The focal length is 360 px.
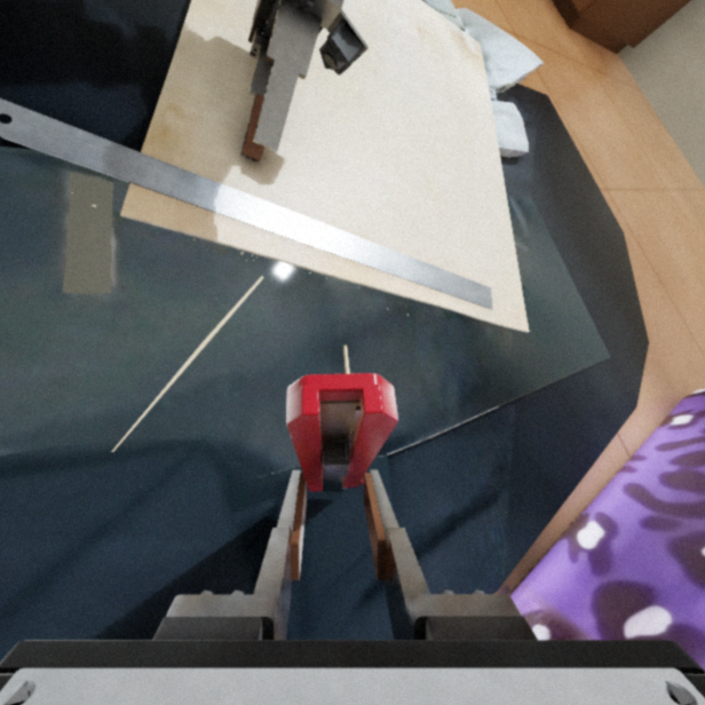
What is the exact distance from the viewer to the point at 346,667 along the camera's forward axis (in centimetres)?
7.7

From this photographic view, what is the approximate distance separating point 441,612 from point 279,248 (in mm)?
245

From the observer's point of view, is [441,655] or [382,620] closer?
[441,655]

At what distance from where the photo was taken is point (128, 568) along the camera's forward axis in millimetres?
177

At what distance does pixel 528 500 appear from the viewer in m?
0.353

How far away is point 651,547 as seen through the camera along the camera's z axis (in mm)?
316

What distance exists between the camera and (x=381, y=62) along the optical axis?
397 mm

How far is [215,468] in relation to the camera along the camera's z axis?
211 millimetres

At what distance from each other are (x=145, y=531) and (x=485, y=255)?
399 millimetres

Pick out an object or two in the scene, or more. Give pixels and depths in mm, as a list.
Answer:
- red utility knife (338, 420): 106 mm
- silver metal ruler (247, 208): 263 mm

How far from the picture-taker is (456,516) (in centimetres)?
30.5

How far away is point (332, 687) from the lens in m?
0.073

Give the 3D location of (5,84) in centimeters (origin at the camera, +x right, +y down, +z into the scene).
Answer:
(-23.3, -18.1, 20.2)

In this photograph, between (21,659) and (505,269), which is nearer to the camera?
(21,659)

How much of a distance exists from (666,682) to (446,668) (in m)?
0.041

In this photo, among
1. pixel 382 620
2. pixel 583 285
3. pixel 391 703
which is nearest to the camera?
pixel 391 703

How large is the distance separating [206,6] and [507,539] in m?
0.538

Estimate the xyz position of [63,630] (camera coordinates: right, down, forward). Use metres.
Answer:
(-0.131, 0.122, 0.162)
